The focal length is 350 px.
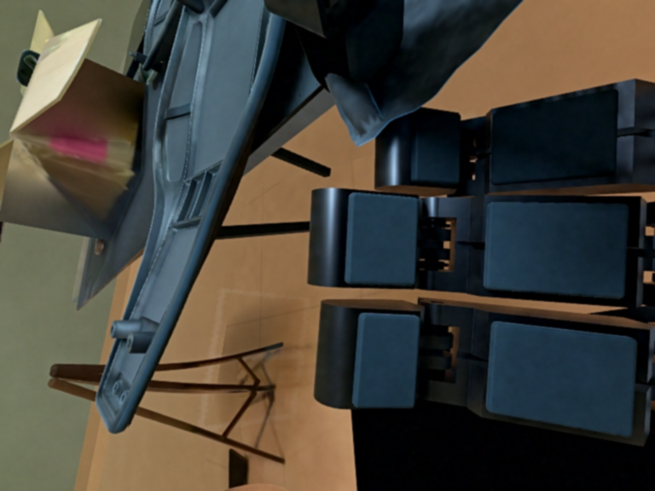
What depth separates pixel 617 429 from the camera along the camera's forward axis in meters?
0.08

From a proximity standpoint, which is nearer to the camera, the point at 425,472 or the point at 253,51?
the point at 253,51

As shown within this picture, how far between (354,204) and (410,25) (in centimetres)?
6.5

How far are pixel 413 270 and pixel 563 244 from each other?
0.04 metres

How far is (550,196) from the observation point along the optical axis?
0.09 metres

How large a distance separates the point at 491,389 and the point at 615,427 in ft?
0.09

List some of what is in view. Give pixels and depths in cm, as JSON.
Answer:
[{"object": "grey plastic casing", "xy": [199, 175], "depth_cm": 22.1}, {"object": "cardboard box", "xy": [61, 124], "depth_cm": 37.2}]

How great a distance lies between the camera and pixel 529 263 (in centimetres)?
8.5

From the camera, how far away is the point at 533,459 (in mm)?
338

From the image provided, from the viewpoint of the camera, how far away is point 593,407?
0.260 feet

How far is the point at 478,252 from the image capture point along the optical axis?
91mm

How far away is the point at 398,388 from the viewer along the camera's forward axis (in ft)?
0.27

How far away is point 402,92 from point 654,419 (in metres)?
0.11

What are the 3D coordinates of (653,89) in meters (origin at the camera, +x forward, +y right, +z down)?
(0.090, 0.084, -0.040)

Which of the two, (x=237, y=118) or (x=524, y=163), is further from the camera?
(x=237, y=118)

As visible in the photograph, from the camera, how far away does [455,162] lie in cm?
10.7

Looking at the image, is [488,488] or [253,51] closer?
[253,51]

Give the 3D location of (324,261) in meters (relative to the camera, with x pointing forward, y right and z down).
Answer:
(0.085, -0.001, 0.004)
